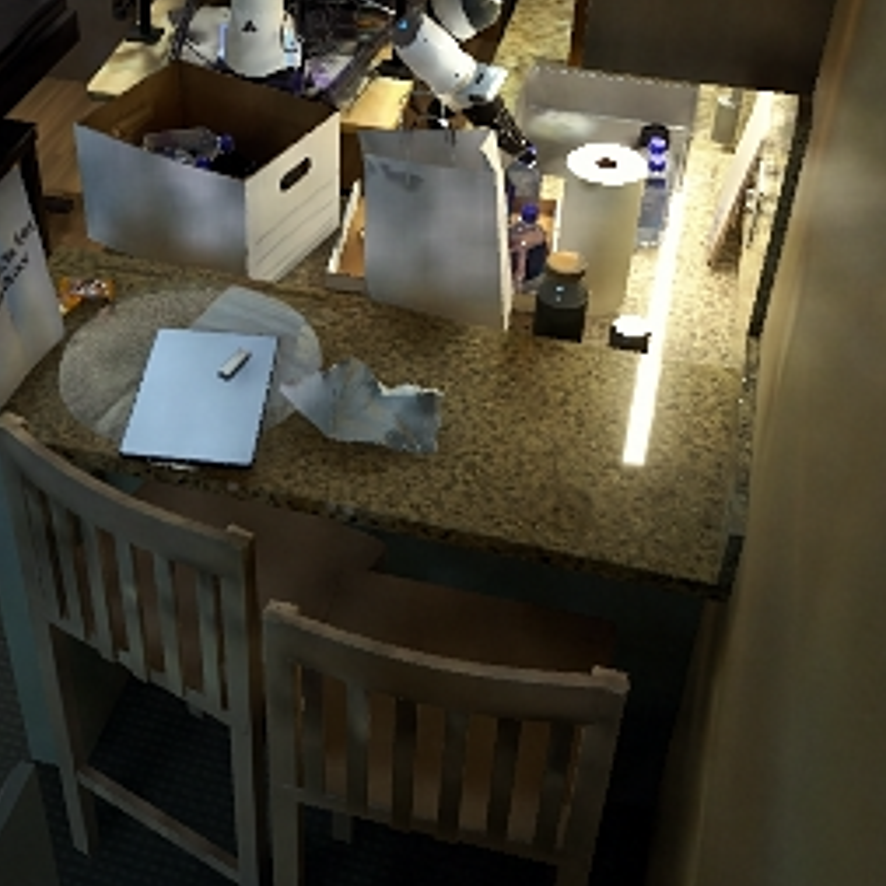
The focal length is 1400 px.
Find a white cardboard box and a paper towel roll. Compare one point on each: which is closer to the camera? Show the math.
White cardboard box: at (124, 187), depth ≈ 259.1 cm
Paper towel roll: at (611, 190), depth ≈ 232.9 cm
Compare the depths: 232.9 < 259.1
Closer: paper towel roll
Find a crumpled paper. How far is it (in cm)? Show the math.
Location: (327, 393)
Edge pixels: (277, 387), (440, 415)
Apparent size = √((440 − 277)² + (415 − 387)²) = 165 px
Actual size ≈ 24.5 cm
Depth = focal length × actual size / apparent size = 1400 × 24.5 / 165 = 207.9 cm
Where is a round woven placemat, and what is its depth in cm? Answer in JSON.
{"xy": [110, 379], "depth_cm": 221.2}
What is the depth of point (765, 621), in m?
1.415
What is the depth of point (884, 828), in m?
0.738
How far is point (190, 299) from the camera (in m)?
2.373
